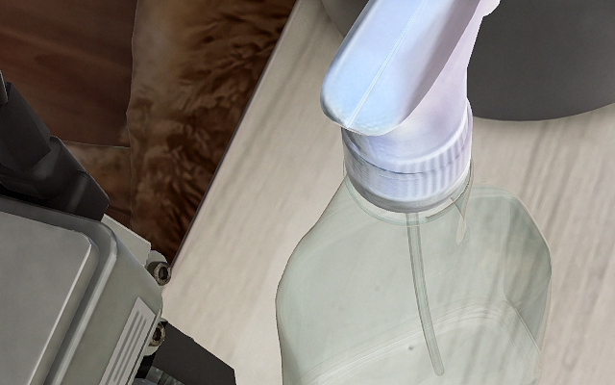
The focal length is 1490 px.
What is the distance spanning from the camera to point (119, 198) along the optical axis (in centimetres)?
116.3

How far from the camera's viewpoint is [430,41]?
0.34m

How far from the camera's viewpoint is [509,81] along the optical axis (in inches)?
23.63

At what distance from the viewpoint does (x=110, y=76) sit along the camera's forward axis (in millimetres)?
1244

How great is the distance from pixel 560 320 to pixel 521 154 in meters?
0.07

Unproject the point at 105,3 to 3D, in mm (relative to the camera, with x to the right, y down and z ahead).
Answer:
(-173, -161, 1276)

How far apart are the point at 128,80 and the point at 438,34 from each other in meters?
0.92

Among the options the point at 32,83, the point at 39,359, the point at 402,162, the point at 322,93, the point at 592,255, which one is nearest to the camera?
the point at 39,359

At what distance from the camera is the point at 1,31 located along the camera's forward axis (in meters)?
1.27

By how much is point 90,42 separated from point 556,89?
0.72 metres

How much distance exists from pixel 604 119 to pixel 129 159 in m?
0.60

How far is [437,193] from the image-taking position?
386 millimetres

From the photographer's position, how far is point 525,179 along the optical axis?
0.62 m

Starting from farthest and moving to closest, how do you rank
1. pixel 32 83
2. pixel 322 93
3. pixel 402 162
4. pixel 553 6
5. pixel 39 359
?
pixel 32 83 → pixel 553 6 → pixel 402 162 → pixel 322 93 → pixel 39 359

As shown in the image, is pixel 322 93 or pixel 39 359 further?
pixel 322 93

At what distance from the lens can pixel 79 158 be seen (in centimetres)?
117.6

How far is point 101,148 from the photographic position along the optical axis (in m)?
1.18

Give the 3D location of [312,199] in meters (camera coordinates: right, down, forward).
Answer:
(0.002, 0.003, 0.623)

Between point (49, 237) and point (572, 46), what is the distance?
15.13 inches

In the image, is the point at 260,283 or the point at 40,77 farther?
the point at 40,77

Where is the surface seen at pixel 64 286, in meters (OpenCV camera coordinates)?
(-0.036, 0.014, 0.221)

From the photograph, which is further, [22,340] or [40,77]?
[40,77]
